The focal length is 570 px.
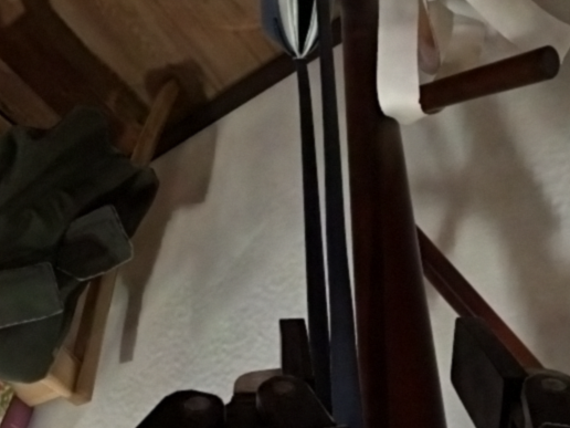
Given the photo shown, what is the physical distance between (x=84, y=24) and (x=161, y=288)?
682mm

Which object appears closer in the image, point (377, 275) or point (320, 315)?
point (377, 275)

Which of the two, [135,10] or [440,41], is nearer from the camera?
[440,41]

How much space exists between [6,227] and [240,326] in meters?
0.351

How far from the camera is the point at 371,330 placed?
11.27 inches

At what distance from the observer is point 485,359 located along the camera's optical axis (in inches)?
5.51

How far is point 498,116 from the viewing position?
0.806 metres

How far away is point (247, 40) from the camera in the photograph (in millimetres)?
1366

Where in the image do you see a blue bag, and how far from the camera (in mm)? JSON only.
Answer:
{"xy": [308, 0], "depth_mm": 786}

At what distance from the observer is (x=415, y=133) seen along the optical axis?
0.893 m

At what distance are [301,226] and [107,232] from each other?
0.984ft

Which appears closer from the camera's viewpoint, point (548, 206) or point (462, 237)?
point (548, 206)

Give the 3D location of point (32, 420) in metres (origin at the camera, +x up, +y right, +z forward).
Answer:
(-0.394, -0.482, 1.038)

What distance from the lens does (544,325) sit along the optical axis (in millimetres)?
565

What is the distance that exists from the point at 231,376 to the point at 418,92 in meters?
0.521

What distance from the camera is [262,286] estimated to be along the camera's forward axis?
87.7 centimetres

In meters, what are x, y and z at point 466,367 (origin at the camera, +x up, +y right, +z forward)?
(-0.042, 0.049, 0.153)

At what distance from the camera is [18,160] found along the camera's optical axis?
69.7cm

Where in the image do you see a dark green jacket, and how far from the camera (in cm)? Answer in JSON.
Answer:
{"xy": [4, 310], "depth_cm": 63.4}
